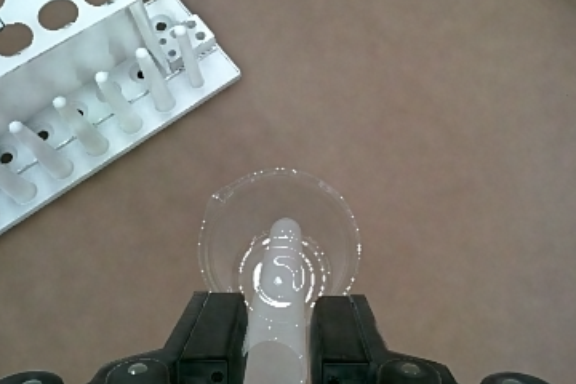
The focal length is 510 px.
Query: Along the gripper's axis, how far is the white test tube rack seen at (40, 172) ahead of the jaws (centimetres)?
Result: 20.1
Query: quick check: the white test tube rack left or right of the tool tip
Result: left
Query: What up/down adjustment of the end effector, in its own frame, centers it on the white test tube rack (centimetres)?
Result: up by 3.1
